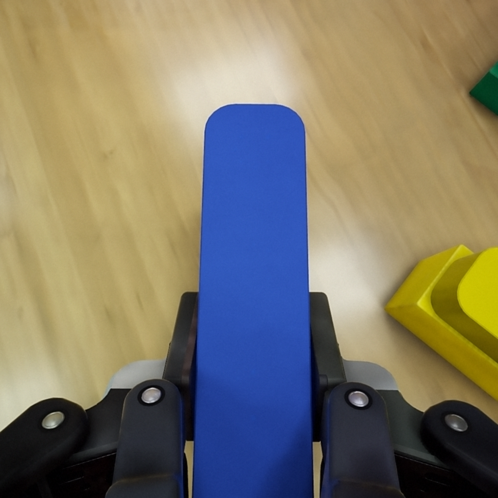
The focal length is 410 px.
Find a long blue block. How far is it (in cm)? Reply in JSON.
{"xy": [272, 378], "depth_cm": 9.8}
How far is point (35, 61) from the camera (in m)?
0.217
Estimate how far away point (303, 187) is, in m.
0.108
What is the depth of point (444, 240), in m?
0.199
